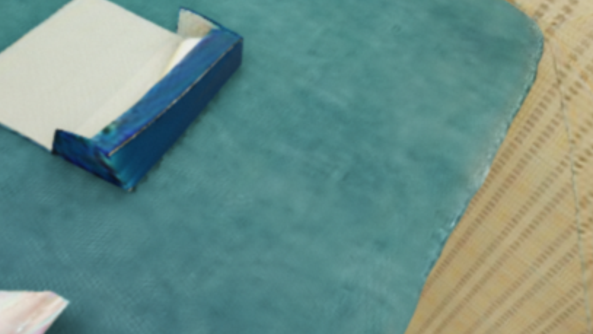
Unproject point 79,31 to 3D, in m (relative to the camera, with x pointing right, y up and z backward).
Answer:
(-0.178, 0.111, -0.538)

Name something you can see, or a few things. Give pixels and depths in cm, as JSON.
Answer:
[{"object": "open box", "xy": [35, 86], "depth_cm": 49.1}]

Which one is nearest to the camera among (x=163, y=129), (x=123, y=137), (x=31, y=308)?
(x=31, y=308)

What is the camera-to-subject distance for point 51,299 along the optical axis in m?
0.35

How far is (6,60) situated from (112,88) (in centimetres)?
7.8

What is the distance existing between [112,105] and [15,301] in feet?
0.62

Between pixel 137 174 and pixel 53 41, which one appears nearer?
pixel 137 174

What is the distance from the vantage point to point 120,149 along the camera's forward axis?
0.44 m

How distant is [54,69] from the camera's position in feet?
1.66

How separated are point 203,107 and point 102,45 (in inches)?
3.92

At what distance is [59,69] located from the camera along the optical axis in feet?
1.67

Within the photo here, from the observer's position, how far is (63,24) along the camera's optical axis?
539mm

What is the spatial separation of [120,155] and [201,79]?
3.80 inches

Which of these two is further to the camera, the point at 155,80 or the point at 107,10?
the point at 107,10

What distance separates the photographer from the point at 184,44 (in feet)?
1.78

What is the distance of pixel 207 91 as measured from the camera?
20.24 inches

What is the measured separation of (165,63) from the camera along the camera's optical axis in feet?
1.76

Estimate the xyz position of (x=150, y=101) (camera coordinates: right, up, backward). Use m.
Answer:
(-0.105, 0.047, -0.466)
